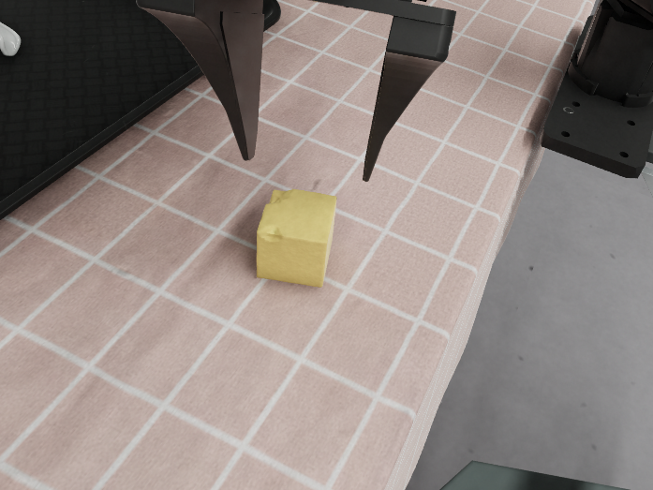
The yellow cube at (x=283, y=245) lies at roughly 32.5 centimeters from the camera.
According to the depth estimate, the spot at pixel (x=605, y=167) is 41.6 centimeters from the camera.
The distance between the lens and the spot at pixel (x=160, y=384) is 30.6 centimeters.
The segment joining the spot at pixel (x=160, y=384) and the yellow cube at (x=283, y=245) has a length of 8.1 centimeters.
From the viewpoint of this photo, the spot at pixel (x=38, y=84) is 43.5 centimeters away.
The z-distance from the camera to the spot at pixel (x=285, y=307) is 33.7 centimeters.
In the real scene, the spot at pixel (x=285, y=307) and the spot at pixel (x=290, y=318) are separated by 0.7 centimeters, point to point.
